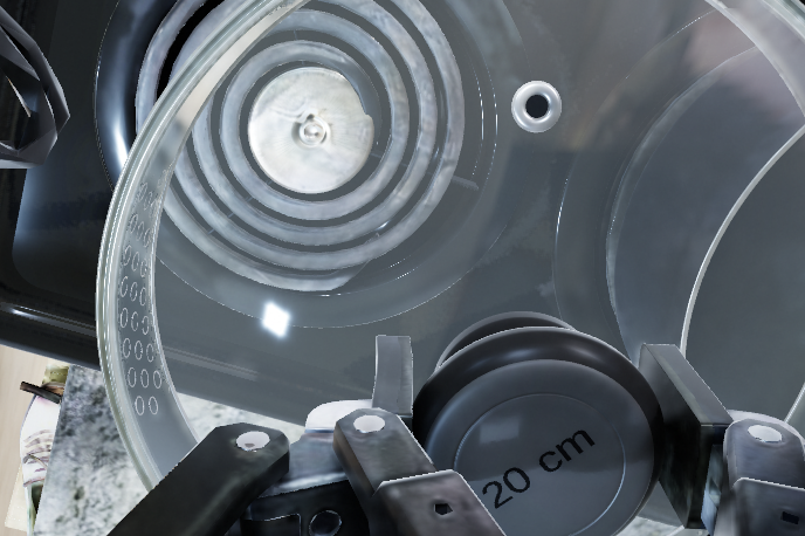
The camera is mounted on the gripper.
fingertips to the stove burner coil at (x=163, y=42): Left: 12.4 centimeters, then up: 6.7 centimeters, then forward: 17.3 centimeters
